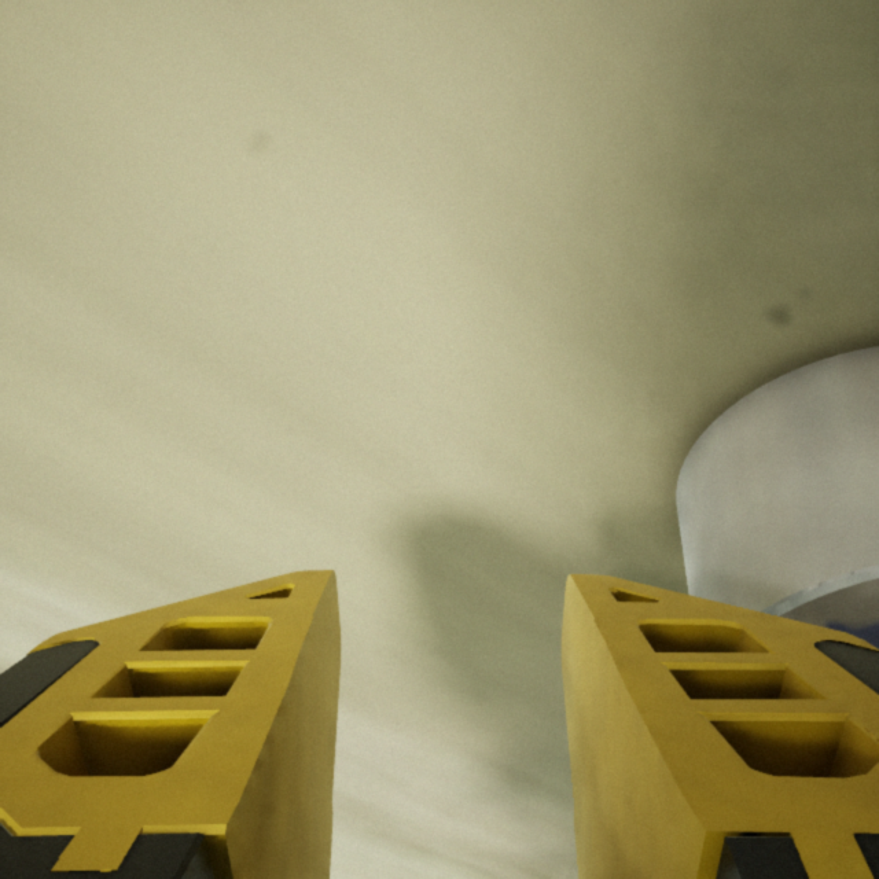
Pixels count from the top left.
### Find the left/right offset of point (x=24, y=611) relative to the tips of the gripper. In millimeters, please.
Around 130 millimeters left.

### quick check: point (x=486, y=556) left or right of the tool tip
Right!

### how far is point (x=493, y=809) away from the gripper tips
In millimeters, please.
Point (x=493, y=809) is 276 millimeters away.

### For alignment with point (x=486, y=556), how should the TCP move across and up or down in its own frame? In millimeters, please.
It's 11 millimeters right and 56 millimeters down in the gripper's frame.

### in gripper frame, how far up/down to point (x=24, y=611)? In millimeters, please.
For the arm to point straight at point (x=24, y=611), its up/down shift in gripper coordinates is 94 millimeters down.

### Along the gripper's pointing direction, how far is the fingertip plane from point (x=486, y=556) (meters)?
Point (x=486, y=556) is 0.097 meters ahead.

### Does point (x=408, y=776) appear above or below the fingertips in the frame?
Point (x=408, y=776) appears below the fingertips in the frame.

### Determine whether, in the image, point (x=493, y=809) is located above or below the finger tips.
In the image, point (x=493, y=809) is below the finger tips.

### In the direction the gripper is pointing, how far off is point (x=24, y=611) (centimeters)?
12.3 centimeters ahead.

